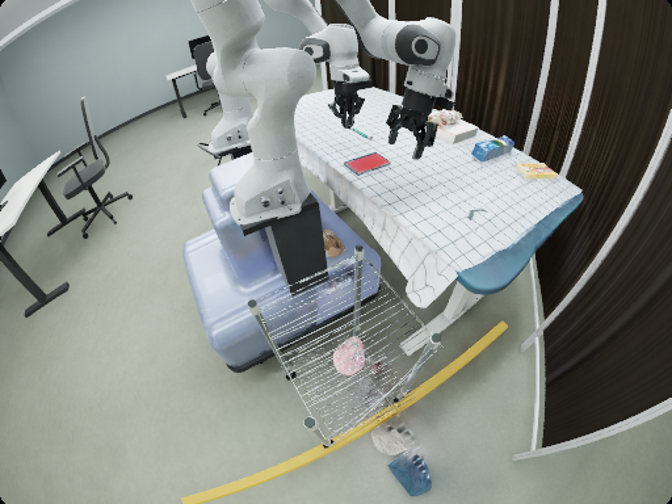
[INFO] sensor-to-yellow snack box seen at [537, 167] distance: 80.7 cm
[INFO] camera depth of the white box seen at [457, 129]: 95.6 cm
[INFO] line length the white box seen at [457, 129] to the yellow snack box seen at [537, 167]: 33.5 cm
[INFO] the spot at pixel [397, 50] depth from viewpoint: 44.8 cm
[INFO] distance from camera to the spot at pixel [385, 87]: 169.4 cm
